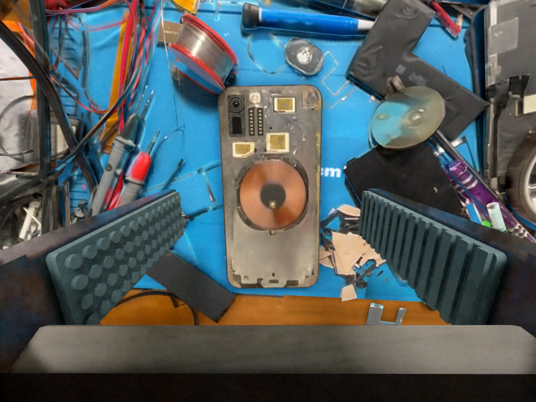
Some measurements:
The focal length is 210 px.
Nearer to the end effector: the grey test probe at (139, 176) or the phone back housing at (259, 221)? the phone back housing
Does the clear suction cup at (405, 121) appear on the left or right relative to the tool tip? right
how far should the hand go to the side and up or down to be in front of the blue screwdriver at (286, 20) right 1cm, then up 11cm
how far to strafe and how far to raise or lower to aim at the small whitish cylinder at (495, 221) right 16cm, then down 2cm
